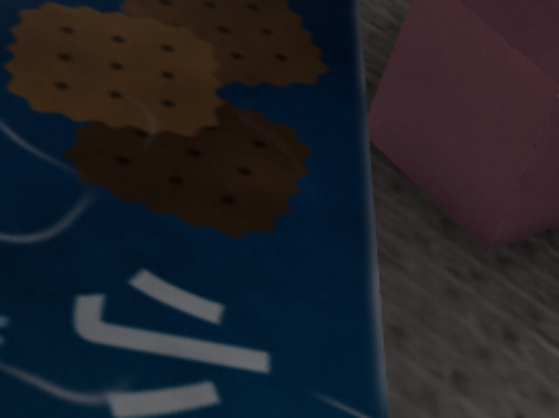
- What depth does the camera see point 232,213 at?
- Roughly 14.9 cm.
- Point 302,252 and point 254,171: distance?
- It comes to 1.4 cm.
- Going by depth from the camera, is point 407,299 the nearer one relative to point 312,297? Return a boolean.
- false
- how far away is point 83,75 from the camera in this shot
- The camera is 16.1 cm from point 83,75.
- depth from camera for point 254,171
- Point 254,171 sits about 15.6 cm away.
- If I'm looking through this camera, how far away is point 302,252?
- Approximately 14.7 cm.
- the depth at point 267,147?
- Approximately 16.1 cm.
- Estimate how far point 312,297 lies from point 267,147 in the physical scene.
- Roughly 2.6 cm.
